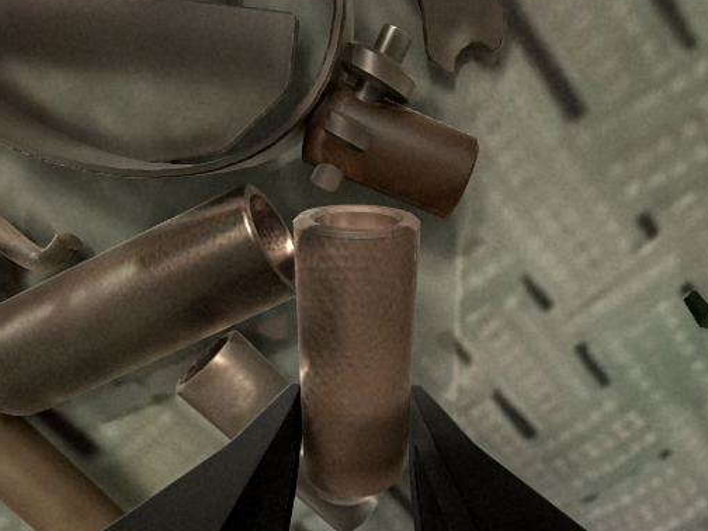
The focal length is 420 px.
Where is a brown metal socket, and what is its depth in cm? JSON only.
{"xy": [364, 247], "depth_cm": 8.1}
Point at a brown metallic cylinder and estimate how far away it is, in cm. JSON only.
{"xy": [52, 319], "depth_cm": 12.2}
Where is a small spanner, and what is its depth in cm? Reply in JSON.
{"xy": [457, 9], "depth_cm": 12.0}
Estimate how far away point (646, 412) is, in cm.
17.0
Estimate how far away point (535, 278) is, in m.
0.154
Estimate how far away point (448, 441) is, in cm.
7.6
